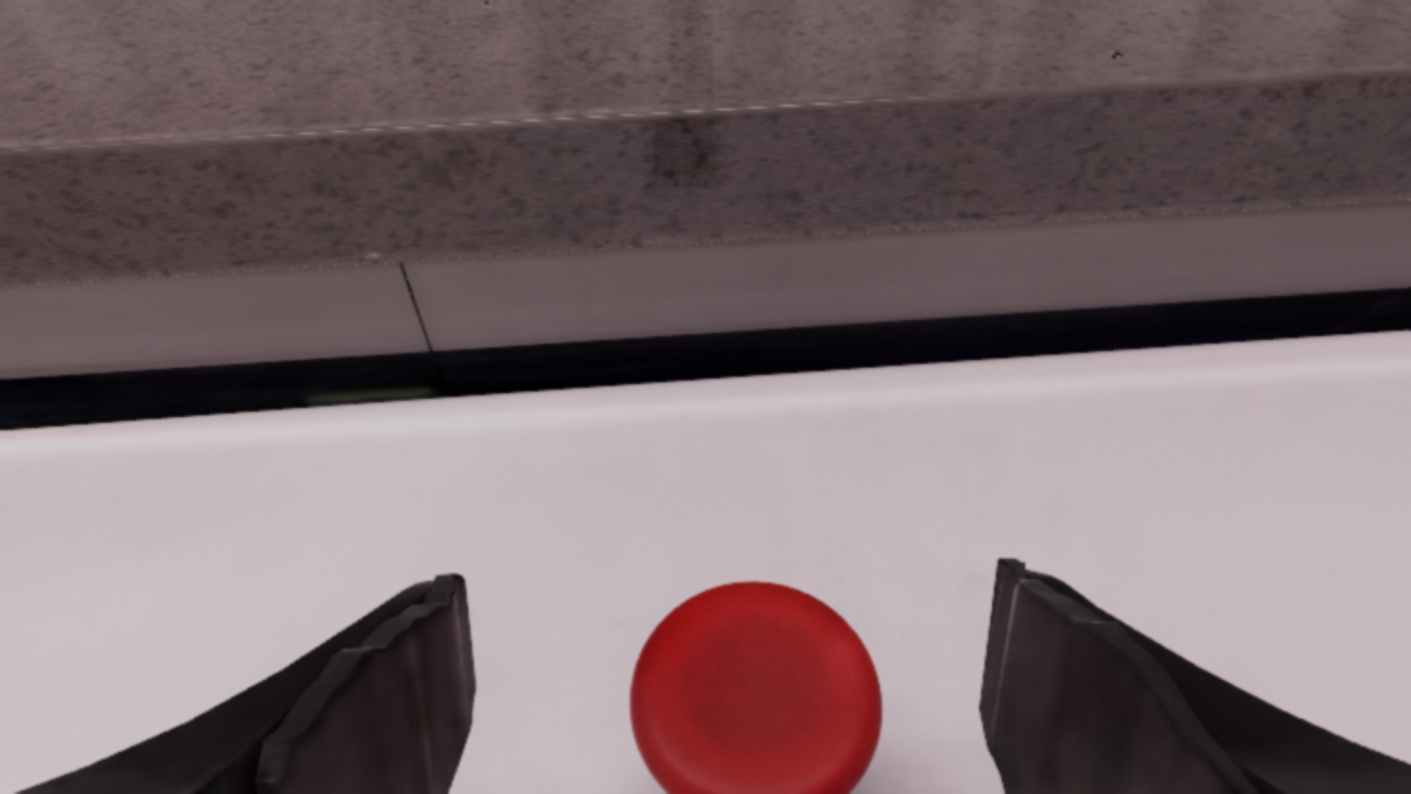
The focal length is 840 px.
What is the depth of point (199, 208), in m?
0.216
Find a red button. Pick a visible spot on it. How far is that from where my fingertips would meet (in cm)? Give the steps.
Where the fingertips would meet: at (723, 619), depth: about 12.1 cm
Red button: at (713, 675), depth: about 12.4 cm
Ahead = object depth - fingertip depth = 12.4 - 12.1 = 0.3 cm
Right of the fingertips: about -0.1 cm
Down from the fingertips: about 0.9 cm
Straight-line distance = sqrt(ahead^2 + right^2 + down^2) = sqrt(0.3^2 + (-0.1)^2 + 0.9^2) = 1.0 cm
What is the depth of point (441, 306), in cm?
26.6
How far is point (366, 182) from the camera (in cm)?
21.4
